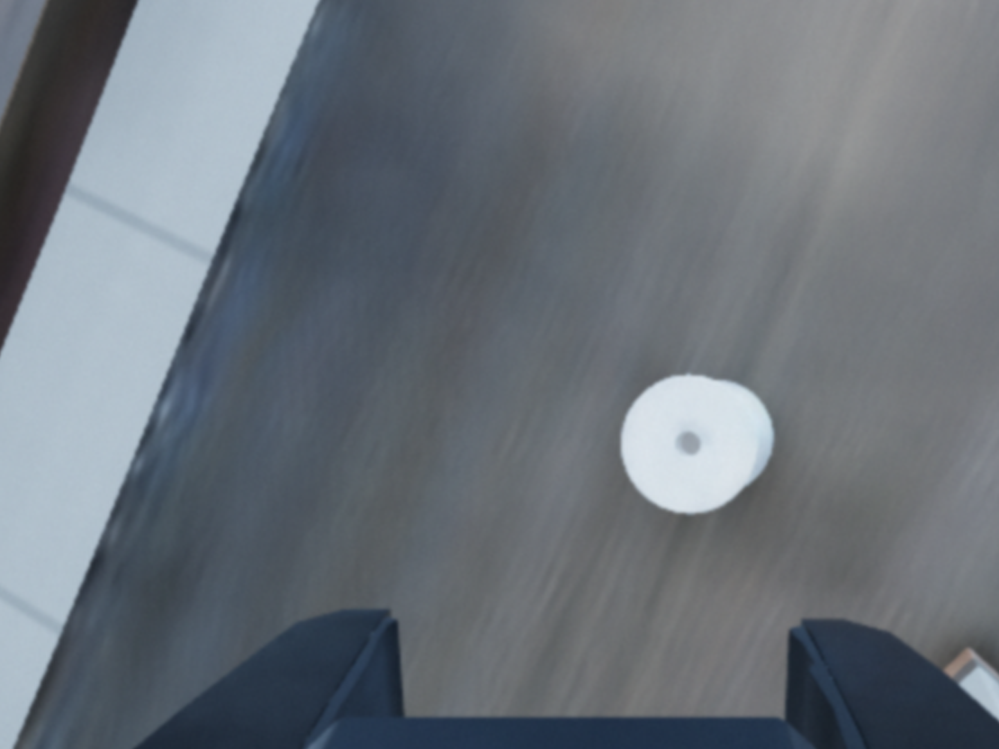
which direction should the robot hand go, and how much, to face the white spool straight on
(a) right by 0.021 m, up by 0.010 m (b) left by 0.021 m, up by 0.010 m
-> (a) right by 0.021 m, up by 0.010 m
Identify whether the point at (x=140, y=583) is left or right of the gripper in the image.
(a) right (b) left
-> (b) left
tcp to the white spool along the approach axis, how far
(a) 0.272 m (b) 0.076 m (c) 0.144 m
-> (b) 0.076 m
How far ahead of the fingertips is the point at (x=140, y=583), measured along the gripper's pointing direction?
(a) 0.147 m (b) 0.238 m (c) 0.383 m (d) 0.619 m
-> (a) 0.147 m
